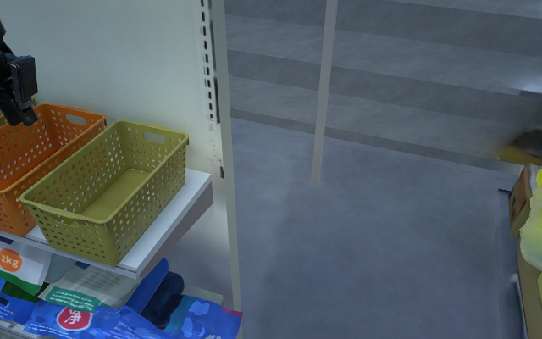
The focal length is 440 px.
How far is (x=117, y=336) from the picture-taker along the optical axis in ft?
3.167

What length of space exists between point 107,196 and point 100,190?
17 millimetres

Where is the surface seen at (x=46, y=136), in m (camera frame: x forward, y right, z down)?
(0.975, -0.495, -0.072)

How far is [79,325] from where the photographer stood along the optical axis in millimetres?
990

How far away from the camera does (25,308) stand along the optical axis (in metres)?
1.041

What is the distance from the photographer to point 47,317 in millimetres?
1022

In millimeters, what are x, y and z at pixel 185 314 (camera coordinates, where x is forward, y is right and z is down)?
(1097, -211, 359)

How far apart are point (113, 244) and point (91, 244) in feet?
0.130

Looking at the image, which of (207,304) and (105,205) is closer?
(105,205)

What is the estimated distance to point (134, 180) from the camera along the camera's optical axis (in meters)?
0.928

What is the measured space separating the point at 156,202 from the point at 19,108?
276 mm

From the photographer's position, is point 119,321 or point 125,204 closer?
point 125,204

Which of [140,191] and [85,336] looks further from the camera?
[85,336]

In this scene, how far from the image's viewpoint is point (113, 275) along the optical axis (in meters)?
1.062

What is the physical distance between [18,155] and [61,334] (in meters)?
0.413

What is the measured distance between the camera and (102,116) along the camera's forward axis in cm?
91.6

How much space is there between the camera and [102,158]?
873 millimetres
